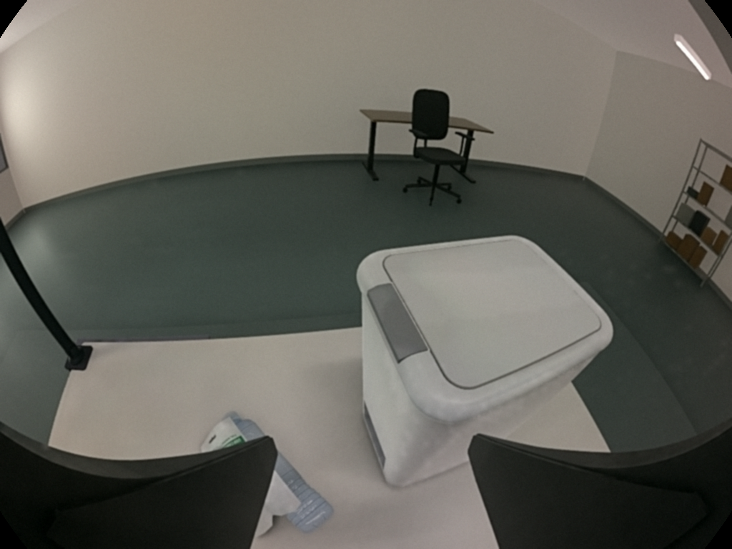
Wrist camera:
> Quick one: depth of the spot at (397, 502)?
About 15.0 in.
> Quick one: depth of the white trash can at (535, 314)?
About 9.4 in.
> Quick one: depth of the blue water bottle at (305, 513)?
About 12.5 in.
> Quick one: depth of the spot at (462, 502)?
About 14.9 in.
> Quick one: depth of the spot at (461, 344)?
About 8.3 in.
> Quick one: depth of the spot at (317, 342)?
About 24.8 in.
